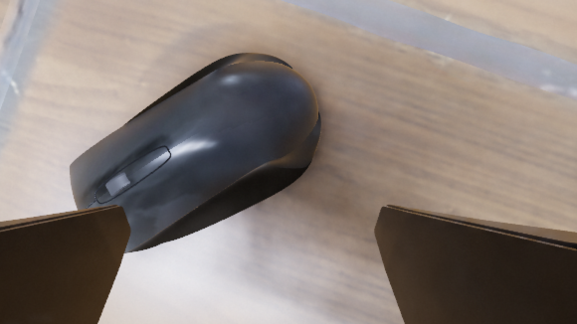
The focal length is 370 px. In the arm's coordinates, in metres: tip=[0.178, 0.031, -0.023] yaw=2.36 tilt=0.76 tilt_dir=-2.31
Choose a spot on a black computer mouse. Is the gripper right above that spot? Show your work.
Black computer mouse: at (185, 157)
Spot straight below the gripper: (260, 203)
Gap right in the picture: about -0.027 m
Gap up in the picture: about 0.020 m
Picture right, in the arm's axes = (cos(yaw), sin(yaw)) = (cos(2.36), sin(2.36)) = (-0.710, 0.704)
Picture up, in the arm's axes = (-sin(yaw), cos(yaw)) = (-0.704, -0.710)
Move = gap right * picture right + gap up * picture up = -0.027 * (-0.710, 0.704) + 0.020 * (-0.704, -0.710) = (0.005, -0.033) m
Goal = tip + move = (0.178, 0.031) + (0.005, -0.033) = (0.183, -0.002) m
Distance to move = sqrt(0.005^2 + (-0.033)^2) = 0.033 m
Lined up (within 0.02 m)? 0.033 >= 0.02, so no
